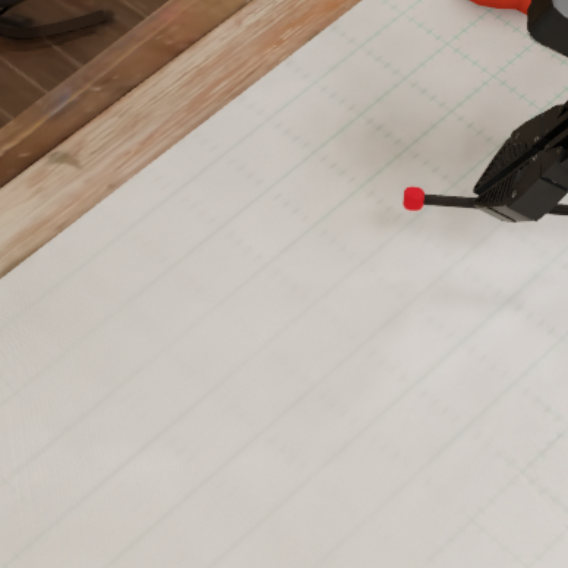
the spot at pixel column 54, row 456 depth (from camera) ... 112.9cm
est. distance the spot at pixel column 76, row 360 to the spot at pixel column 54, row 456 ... 7.7cm
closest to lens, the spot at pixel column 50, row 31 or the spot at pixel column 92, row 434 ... the spot at pixel column 92, row 434
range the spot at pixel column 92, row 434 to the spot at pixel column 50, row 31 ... 131.1cm
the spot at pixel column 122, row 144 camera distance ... 129.0cm
